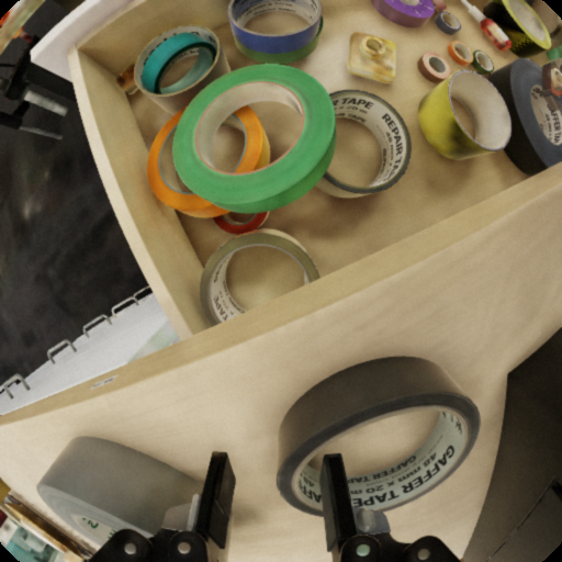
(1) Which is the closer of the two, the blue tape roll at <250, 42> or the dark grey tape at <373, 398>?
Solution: dark grey tape
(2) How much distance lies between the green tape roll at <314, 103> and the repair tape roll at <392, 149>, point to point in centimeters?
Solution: 9.5
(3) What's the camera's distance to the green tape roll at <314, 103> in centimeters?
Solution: 14.3
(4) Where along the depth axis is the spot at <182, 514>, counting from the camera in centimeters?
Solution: 6.2
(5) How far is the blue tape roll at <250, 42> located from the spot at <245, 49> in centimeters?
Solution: 3.0
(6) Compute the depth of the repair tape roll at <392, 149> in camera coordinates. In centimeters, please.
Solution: 19.9
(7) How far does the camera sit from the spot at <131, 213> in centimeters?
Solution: 15.8
